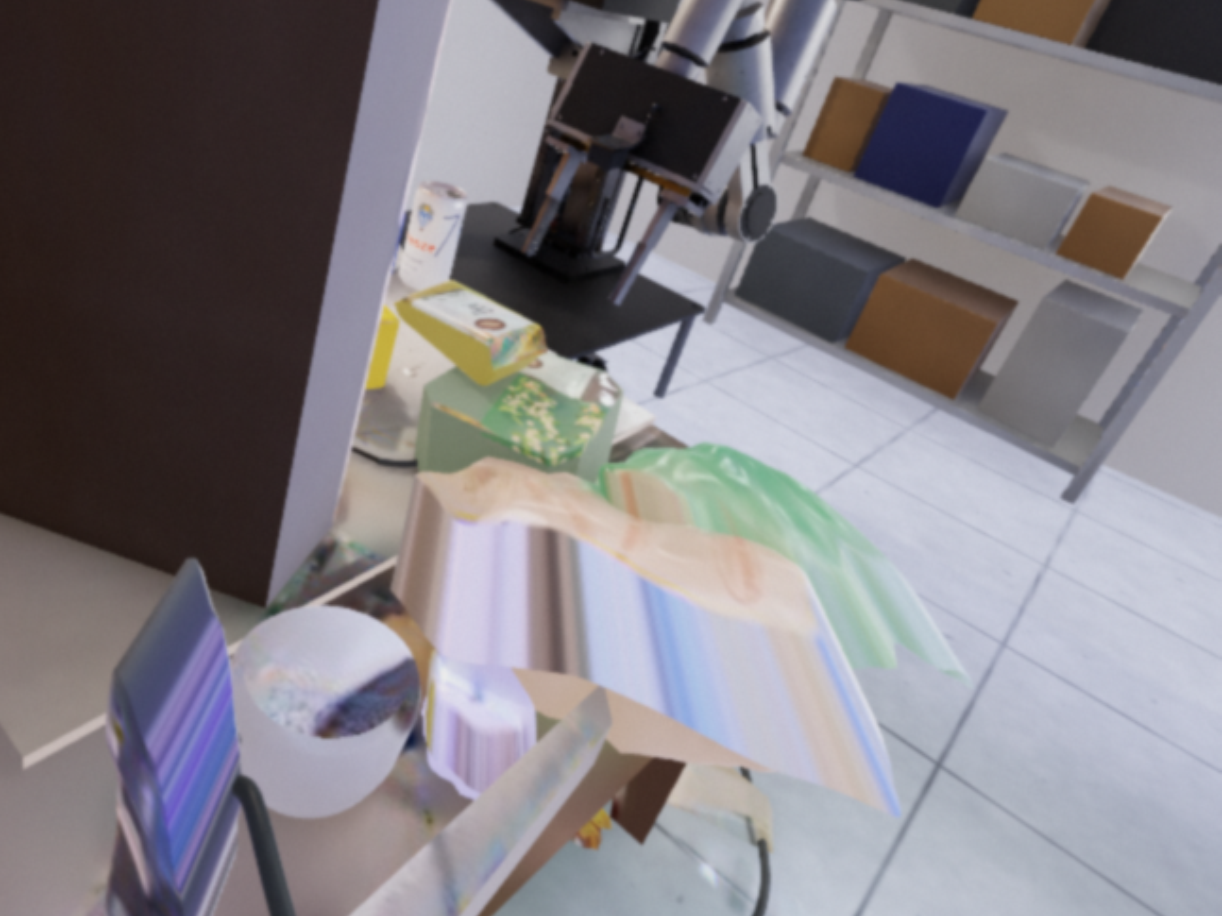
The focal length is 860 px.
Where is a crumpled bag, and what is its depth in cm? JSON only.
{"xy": [622, 622], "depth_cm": 49.3}
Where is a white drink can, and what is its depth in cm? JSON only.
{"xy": [420, 269], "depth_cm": 96.1}
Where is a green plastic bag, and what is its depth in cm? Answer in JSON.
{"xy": [728, 499], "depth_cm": 58.8}
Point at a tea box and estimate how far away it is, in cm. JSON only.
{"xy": [463, 320], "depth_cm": 69.9}
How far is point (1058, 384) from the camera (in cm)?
204.8
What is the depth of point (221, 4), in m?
0.361
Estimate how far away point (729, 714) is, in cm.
44.6
